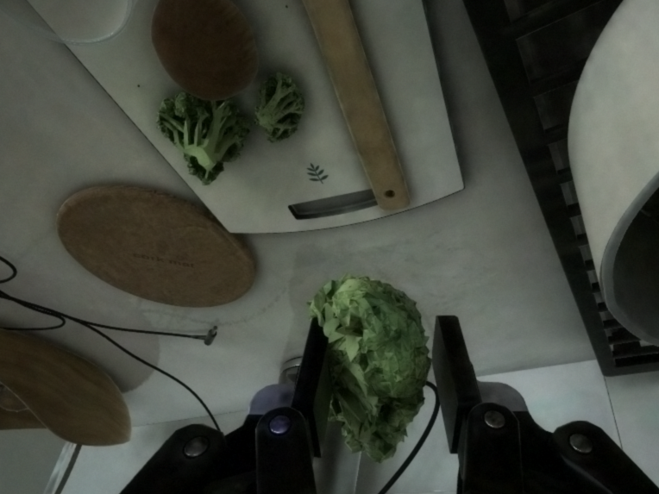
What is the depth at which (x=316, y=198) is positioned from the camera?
1.230ft

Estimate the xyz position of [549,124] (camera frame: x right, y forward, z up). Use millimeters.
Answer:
(147, 295, 81)

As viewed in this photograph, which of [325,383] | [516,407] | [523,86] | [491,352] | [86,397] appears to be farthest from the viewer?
[86,397]

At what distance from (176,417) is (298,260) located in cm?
64.0

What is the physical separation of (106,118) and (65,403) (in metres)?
0.492

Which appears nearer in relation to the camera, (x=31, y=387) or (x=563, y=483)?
(x=563, y=483)

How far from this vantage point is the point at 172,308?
0.568 metres

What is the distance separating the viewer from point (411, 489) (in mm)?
595

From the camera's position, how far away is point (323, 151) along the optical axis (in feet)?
1.101

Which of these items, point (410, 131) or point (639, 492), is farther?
point (410, 131)

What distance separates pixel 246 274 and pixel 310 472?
0.389m

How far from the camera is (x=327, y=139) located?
32.7 centimetres

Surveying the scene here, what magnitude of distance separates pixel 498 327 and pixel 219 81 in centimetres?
41.4

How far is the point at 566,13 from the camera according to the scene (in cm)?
20.5

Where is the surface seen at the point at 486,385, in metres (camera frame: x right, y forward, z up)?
(0.042, 0.117, -0.037)

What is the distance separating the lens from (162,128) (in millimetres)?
317

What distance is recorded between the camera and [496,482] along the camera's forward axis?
0.089 metres

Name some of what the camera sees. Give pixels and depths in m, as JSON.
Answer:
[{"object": "round cork trivet", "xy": [127, 219], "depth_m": 0.426}, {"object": "wooden spatula", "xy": [331, 14], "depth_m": 0.253}, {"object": "black cable", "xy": [211, 334], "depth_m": 0.595}, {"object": "green vegetable", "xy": [373, 314], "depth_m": 0.117}, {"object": "broccoli floret", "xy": [170, 119], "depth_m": 0.309}, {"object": "wooden bowl", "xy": [10, 359], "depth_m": 0.620}]
